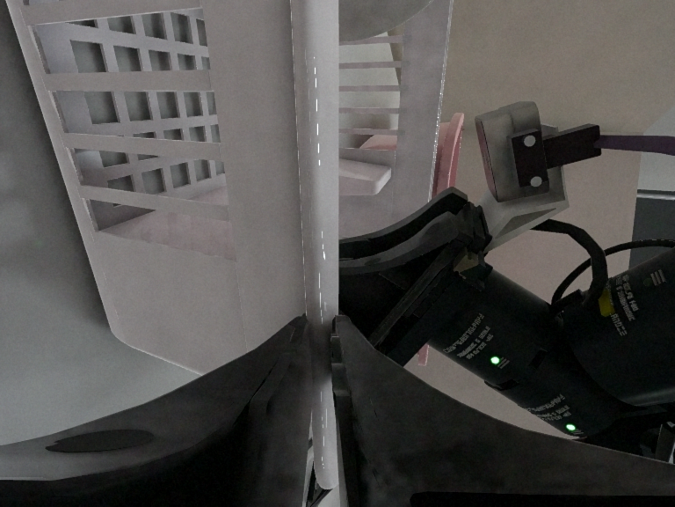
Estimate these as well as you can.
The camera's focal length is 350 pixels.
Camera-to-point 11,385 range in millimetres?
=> 147 mm
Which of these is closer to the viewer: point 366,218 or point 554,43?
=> point 366,218
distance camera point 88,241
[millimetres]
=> 152 mm
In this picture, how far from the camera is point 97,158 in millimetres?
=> 164 mm
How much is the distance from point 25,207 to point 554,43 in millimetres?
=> 766 mm
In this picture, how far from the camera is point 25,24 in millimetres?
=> 116 mm
